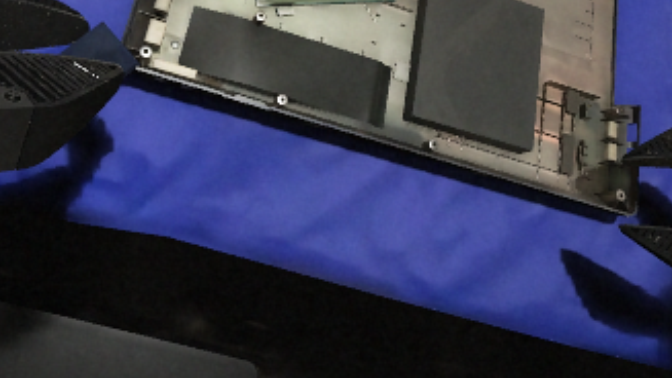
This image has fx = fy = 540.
depth reading for the dark grey flat drive located at (x=481, y=58) (metres)	0.352
depth gap the spot at (x=393, y=309) vs the spot at (x=75, y=210) (metres)	0.877
which farther the spot at (x=596, y=62) or the spot at (x=323, y=66)	spot at (x=596, y=62)
nearer item, the spot at (x=274, y=344) vs the spot at (x=660, y=105)	spot at (x=660, y=105)
